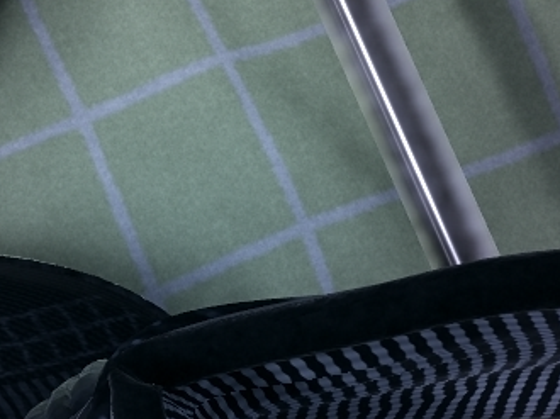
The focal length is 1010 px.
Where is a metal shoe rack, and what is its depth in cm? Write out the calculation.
Position in the image: (442, 175)
Endpoints: (355, 94), (415, 67)
Size in the image = √((415 − 355)² + (94 − 67)²) = 66 px
Physical size ≈ 1.2 cm
Depth = focal length × physical size ÷ size in the image = 1010 × 1.2 ÷ 66 = 18.4 cm
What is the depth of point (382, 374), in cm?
10.6
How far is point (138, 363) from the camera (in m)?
0.095
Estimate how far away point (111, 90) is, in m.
0.249
